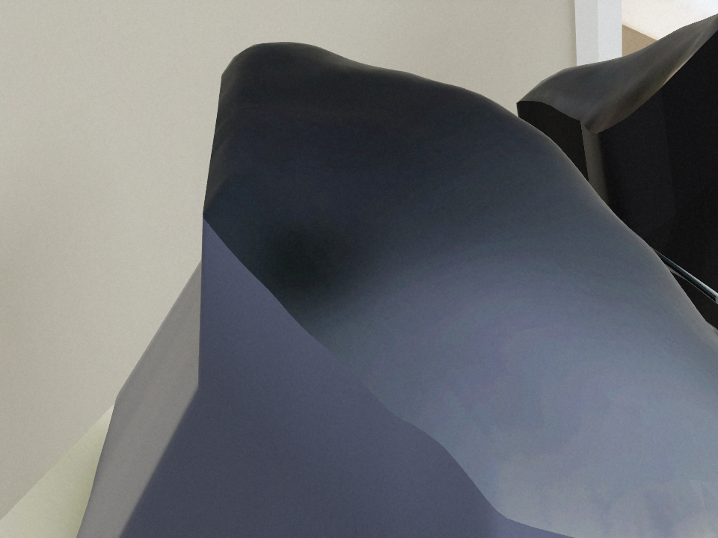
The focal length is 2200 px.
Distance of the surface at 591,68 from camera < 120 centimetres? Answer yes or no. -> Yes
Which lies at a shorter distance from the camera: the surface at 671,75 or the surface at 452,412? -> surface at 452,412
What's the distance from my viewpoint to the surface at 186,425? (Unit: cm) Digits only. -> 43.7
